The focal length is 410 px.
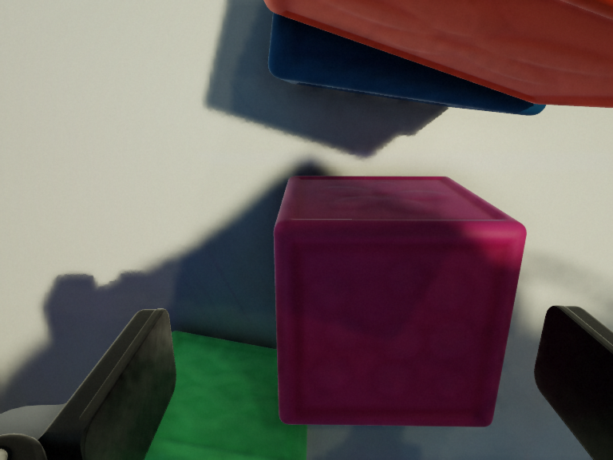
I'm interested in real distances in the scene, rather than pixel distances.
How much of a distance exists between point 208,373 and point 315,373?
2.16 inches

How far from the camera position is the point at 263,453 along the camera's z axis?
0.367ft

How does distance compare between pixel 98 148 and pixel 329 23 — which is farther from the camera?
pixel 98 148

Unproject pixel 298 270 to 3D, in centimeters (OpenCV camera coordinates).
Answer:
(-0.2, 0.9, 8.9)

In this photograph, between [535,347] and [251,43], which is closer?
[251,43]

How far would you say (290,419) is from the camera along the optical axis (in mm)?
101

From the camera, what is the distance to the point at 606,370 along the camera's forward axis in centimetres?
7.4

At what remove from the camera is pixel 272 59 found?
0.075 m

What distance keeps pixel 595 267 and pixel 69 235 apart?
0.616 feet

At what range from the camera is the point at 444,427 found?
16.9cm

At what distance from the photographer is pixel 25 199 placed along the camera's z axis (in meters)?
0.141

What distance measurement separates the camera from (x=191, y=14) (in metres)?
0.122

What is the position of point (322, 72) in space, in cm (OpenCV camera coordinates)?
(0.3, -2.9, 7.5)

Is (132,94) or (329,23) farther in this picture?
(132,94)

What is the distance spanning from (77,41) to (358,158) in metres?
0.094

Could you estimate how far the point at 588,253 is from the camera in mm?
144

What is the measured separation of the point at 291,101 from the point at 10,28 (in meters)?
0.088
